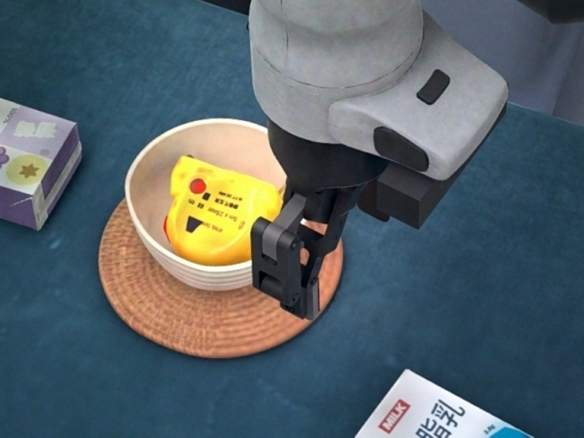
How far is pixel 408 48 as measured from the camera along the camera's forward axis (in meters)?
1.146

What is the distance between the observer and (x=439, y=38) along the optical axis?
1.173 metres

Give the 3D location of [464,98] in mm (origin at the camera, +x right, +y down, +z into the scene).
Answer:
(87, -61, 1160)

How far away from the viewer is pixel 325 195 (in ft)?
4.050

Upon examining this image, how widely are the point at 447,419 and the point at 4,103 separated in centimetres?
37.1

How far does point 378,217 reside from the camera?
1.353 m

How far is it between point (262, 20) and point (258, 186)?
0.288 m

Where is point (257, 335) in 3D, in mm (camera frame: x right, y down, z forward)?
(-22, 73, 1432)

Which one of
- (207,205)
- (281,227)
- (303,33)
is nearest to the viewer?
(303,33)

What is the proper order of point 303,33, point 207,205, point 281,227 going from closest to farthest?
point 303,33 < point 281,227 < point 207,205

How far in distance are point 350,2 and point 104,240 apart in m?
0.431

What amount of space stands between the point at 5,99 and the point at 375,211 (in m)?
0.293

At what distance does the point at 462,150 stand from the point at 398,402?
25.9 centimetres

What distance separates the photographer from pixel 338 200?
1248 mm

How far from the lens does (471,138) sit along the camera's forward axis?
1.153 m

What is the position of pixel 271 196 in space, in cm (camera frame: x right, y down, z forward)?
(-1.3, -1.4, 141.6)

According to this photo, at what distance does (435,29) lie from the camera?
1.176 metres

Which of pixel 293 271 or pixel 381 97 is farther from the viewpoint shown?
pixel 293 271

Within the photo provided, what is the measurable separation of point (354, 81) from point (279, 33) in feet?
0.146

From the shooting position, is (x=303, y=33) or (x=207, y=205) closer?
(x=303, y=33)

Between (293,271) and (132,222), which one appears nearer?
(293,271)

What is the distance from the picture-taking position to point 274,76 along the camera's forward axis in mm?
1152

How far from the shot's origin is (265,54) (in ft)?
3.763
